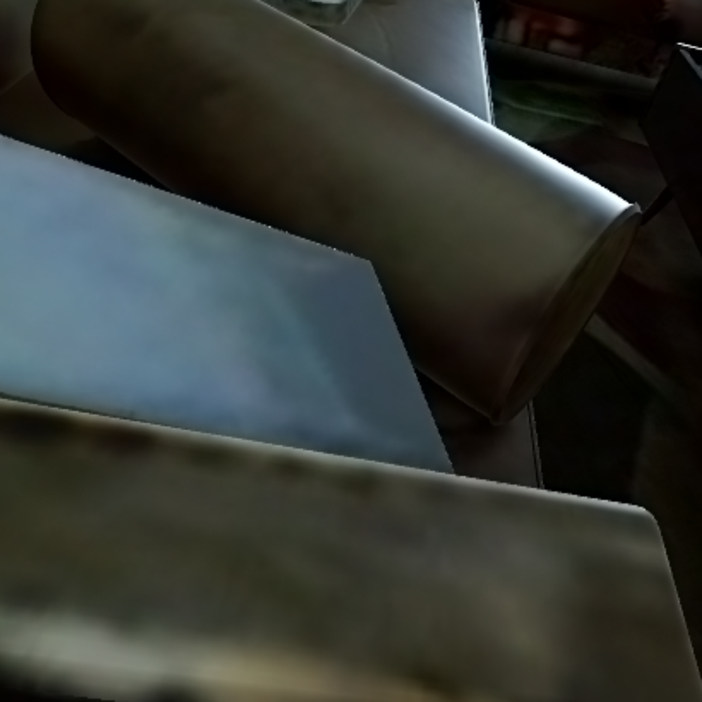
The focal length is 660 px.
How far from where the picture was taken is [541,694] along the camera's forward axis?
0.237m

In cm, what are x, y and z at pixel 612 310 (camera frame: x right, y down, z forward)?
(52.7, -8.4, 128.9)

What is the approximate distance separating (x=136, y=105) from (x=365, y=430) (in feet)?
1.074

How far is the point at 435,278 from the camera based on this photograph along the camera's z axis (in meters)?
0.384

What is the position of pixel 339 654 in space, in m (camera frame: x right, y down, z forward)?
(-0.003, 0.101, 0.237)

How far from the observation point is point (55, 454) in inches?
10.75

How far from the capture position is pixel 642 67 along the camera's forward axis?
1.675m

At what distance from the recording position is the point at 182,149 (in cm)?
47.7

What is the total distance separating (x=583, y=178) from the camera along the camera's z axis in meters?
0.398

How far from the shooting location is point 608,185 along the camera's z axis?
167.1 cm

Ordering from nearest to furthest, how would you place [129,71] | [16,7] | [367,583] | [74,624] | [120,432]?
[74,624], [367,583], [120,432], [129,71], [16,7]

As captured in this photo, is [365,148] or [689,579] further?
[689,579]

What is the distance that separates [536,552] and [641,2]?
172.2 cm

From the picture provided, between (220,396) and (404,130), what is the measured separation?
0.207 m

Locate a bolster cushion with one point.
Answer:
[365, 161]

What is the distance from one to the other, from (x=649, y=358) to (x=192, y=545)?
3.719ft

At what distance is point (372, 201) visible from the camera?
0.399m

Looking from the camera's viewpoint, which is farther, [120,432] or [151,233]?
[151,233]
